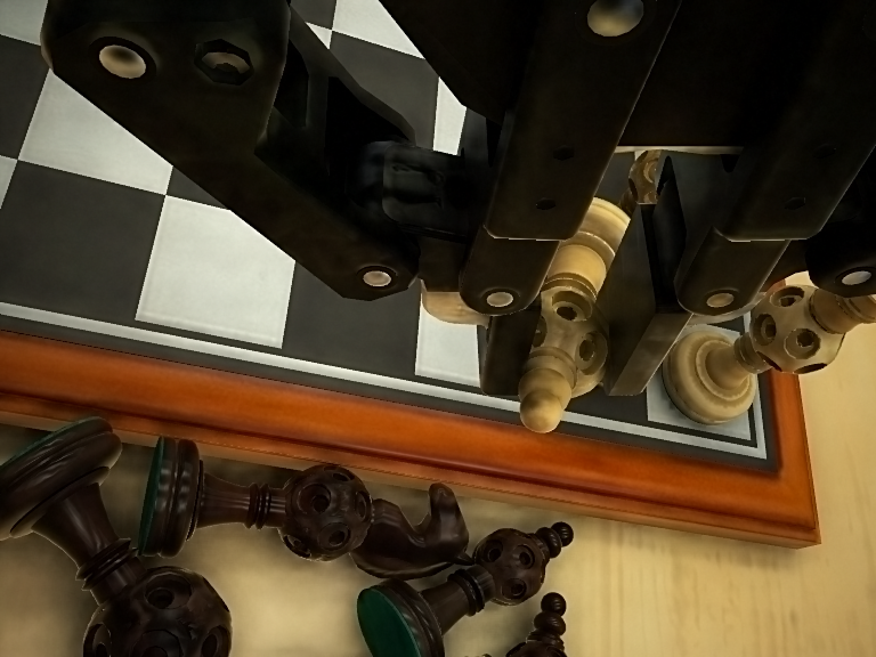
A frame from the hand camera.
* **shift to point the jaws at the dark knight:** 0.054 metres to the left / 0.018 metres down.
* **sideways and up-down TCP shift to the light rook:** 0.074 metres to the right / 0.031 metres up.
* **depth to the dark knight:** 0.213 metres.
* **measured depth of the light rook:** 0.229 metres.
